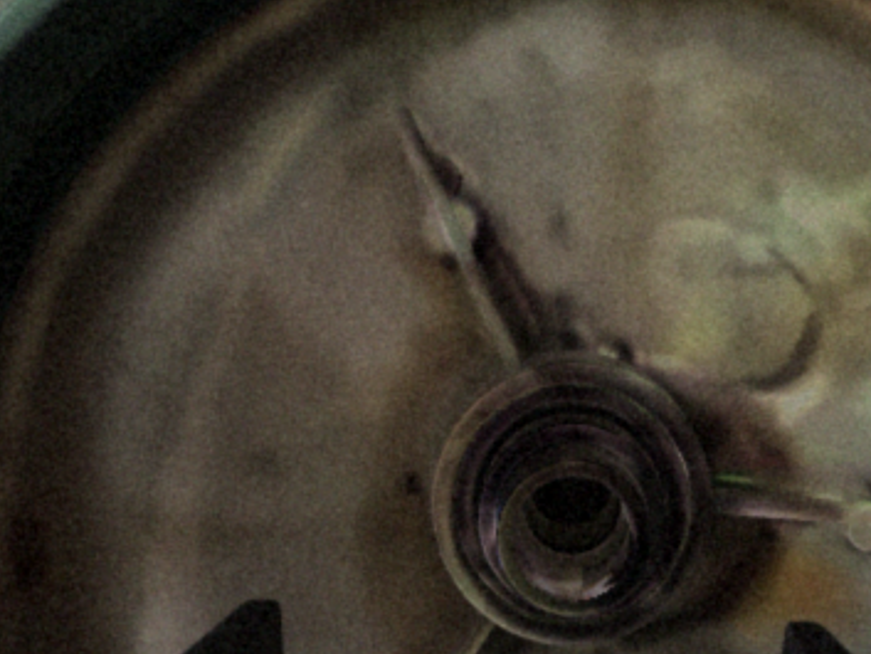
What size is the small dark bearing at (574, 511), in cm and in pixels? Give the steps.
Physical span ≈ 2.5 cm
Edge pixels: (503, 583), (641, 445)
Span in pixels = sqrt((641 - 503)^2 + (583 - 445)^2) = 195 px
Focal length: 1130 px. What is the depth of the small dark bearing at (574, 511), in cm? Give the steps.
Distance from the camera = focal length * physical span / span in pixels = 1130 * 2.5 / 195 = 14.5 cm
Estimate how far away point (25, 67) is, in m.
0.13
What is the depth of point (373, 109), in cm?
16.4
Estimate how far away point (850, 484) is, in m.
0.17
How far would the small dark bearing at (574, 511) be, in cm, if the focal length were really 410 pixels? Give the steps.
Distance from the camera = focal length * physical span / span in pixels = 410 * 2.5 / 195 = 5.3 cm
